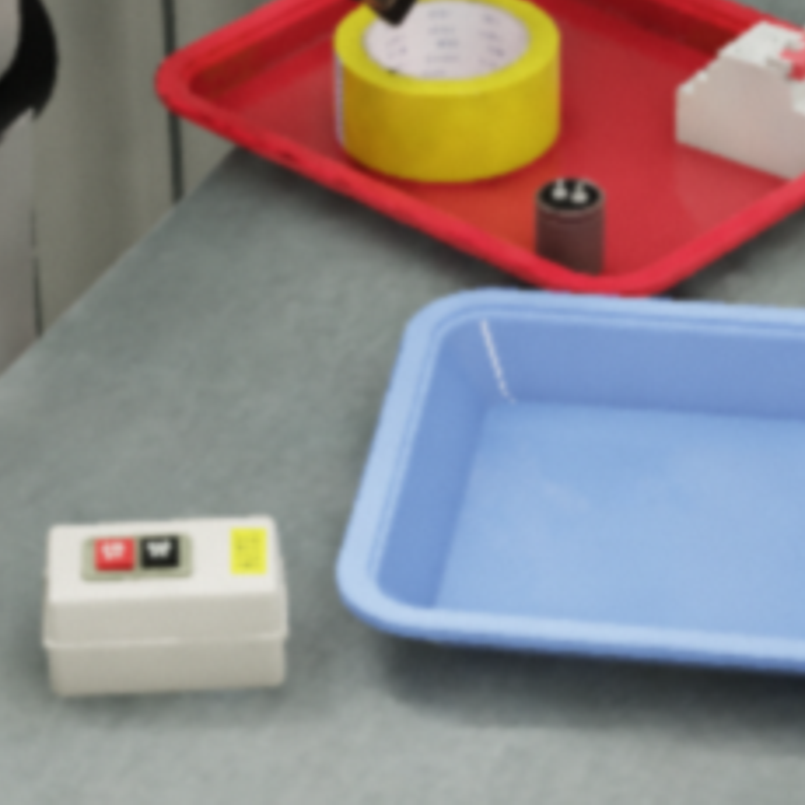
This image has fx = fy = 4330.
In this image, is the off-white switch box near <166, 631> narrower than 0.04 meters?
nope
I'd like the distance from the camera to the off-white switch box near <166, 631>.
The off-white switch box near <166, 631> sits about 1.75 meters away.
